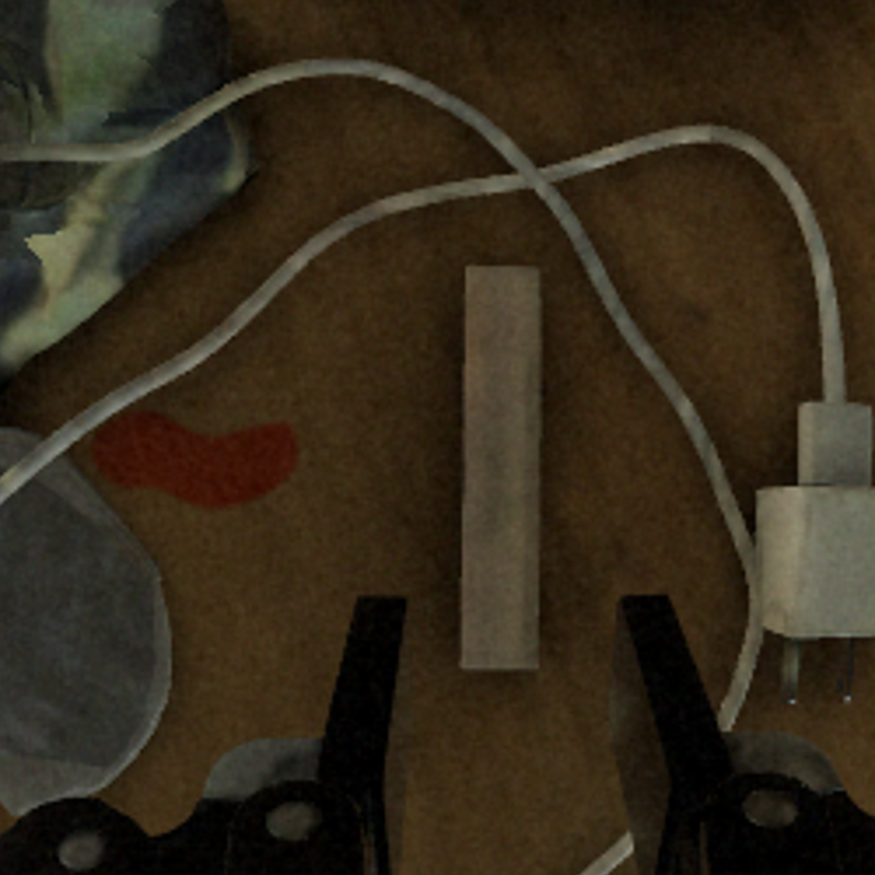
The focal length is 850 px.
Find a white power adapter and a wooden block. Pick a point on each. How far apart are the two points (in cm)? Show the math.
White power adapter: pixel (824, 533), depth: about 15.1 cm
Wooden block: pixel (488, 439), depth: about 15.4 cm
Offset in the image plane: about 6.6 cm
Depth offset = 15.4 - 15.1 = 0.3 cm
Distance = sqrt(offset in the image plane^2 + depth offset^2) = sqrt(6.6^2 + 0.3^2) = 6.6 cm
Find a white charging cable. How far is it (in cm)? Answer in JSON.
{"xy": [838, 463], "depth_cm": 15.6}
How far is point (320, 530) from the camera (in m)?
0.18
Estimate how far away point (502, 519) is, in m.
0.15
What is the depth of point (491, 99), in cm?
18.5
